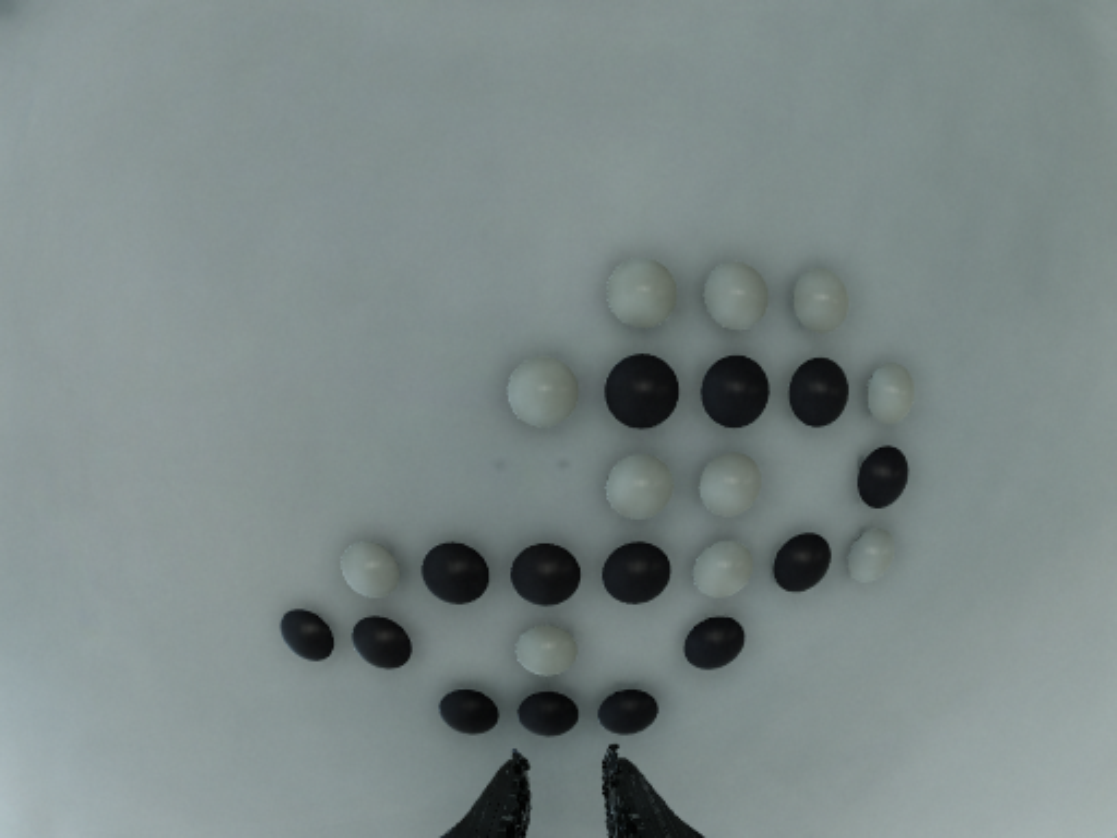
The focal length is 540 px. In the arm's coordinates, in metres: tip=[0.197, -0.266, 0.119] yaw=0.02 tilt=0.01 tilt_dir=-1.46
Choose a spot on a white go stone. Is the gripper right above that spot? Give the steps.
White go stone: pixel (365, 568)
Going straight down, the gripper lands at: (565, 682)
Gap right in the picture: about -0.052 m
Gap up in the picture: about 0.039 m
Picture right, in the arm's axes = (cos(yaw), sin(yaw)) = (cos(0.02), sin(0.02)) = (1.000, 0.020)
Picture up, in the arm's axes = (-sin(yaw), cos(yaw)) = (-0.020, 1.000)
Move = gap right * picture right + gap up * picture up = -0.052 * (1.000, 0.020) + 0.039 * (-0.020, 1.000) = (-0.053, 0.038) m
New position = tip + move = (0.197, -0.266) + (-0.053, 0.038) = (0.144, -0.228) m
Distance to move = sqrt((-0.053)^2 + 0.038^2) = 0.065 m
Lined up (within 0.02 m)? 0.065 >= 0.02, so no
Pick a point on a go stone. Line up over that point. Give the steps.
Go stone: pixel (531, 649)
Going straight down, the gripper lands at: (565, 682)
Gap right in the picture: about -0.009 m
Gap up in the picture: about 0.015 m
Picture right, in the arm's axes = (cos(yaw), sin(yaw)) = (cos(0.02), sin(0.02)) = (1.000, 0.020)
Picture up, in the arm's axes = (-sin(yaw), cos(yaw)) = (-0.020, 1.000)
Move = gap right * picture right + gap up * picture up = -0.009 * (1.000, 0.020) + 0.015 * (-0.020, 1.000) = (-0.009, 0.015) m
New position = tip + move = (0.197, -0.266) + (-0.009, 0.015) = (0.188, -0.251) m
Distance to move = sqrt((-0.009)^2 + 0.015^2) = 0.017 m
Already lined up (within 0.02 m)? 0.017 < 0.02, so yes
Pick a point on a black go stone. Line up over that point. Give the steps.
Black go stone: pixel (633, 387)
Going straight down, the gripper lands at: (565, 682)
Gap right in the picture: about 0.017 m
Gap up in the picture: about 0.087 m
Picture right, in the arm's axes = (cos(yaw), sin(yaw)) = (cos(0.02), sin(0.02)) = (1.000, 0.020)
Picture up, in the arm's axes = (-sin(yaw), cos(yaw)) = (-0.020, 1.000)
Move = gap right * picture right + gap up * picture up = 0.017 * (1.000, 0.020) + 0.087 * (-0.020, 1.000) = (0.015, 0.087) m
New position = tip + move = (0.197, -0.266) + (0.015, 0.087) = (0.212, -0.179) m
Distance to move = sqrt(0.015^2 + 0.087^2) = 0.088 m
Already lined up (within 0.02 m)? 0.088 >= 0.02, so no
